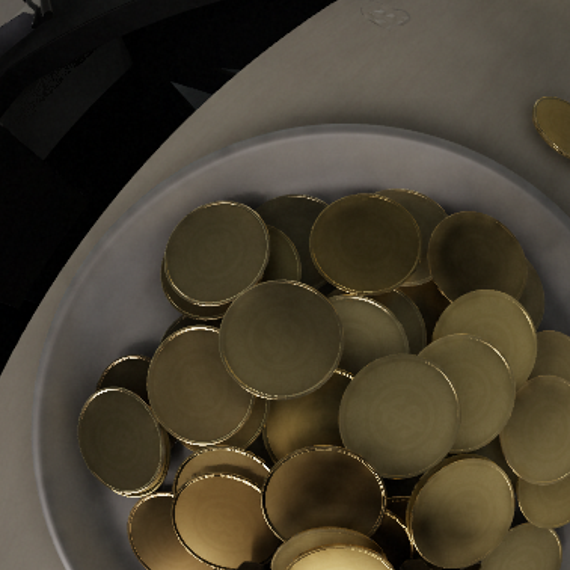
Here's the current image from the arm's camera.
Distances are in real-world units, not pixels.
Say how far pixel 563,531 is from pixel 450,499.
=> 2.0 in
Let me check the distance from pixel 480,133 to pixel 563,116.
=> 1.8 in
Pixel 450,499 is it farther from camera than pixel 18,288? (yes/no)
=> no
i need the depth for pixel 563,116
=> 4.7 in
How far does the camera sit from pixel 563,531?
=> 3.1 in
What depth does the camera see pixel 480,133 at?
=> 4.9 in
